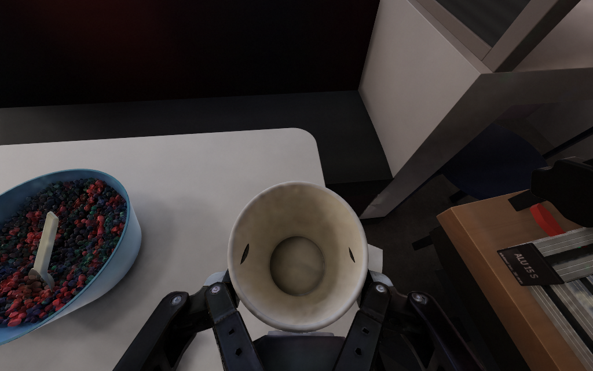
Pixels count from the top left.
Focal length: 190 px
How far off is point (79, 219) from whoever took this picture? Tell me briefly.

The distance from the camera to point (79, 219) is 235 millimeters.

In terms of depth, which comes first from the camera: the white spoon located at (42, 258) or point (213, 182)? Use a full sentence.

Depth-wise, of the white spoon located at (42, 258) and point (213, 182), the nearer is the white spoon located at (42, 258).

Point (465, 314) and the paper cup located at (282, 271): which is further from the camera? Use a full sentence.

Comparing the paper cup located at (282, 271) and point (465, 314), the more distant object is point (465, 314).

Depth check: which is nearer the camera, point (101, 108) or point (33, 369)? Tell me briefly.

Depth-wise, of point (101, 108) and point (33, 369), the nearer is point (33, 369).

How far away does point (13, 189) sit from the point where this was shot? Tell me briefly.

Point (13, 189) is at a depth of 224 millimeters.

How far off is the paper cup located at (282, 271) from the white spoon located at (42, 258)? Use a full sentence.

The 3D distance between the white spoon located at (42, 258) and the paper cup located at (282, 271) comes to 220 millimeters.

Point (223, 207) — depth? Tell me briefly.

The z-distance from the camera to point (223, 207) is 289 millimeters.

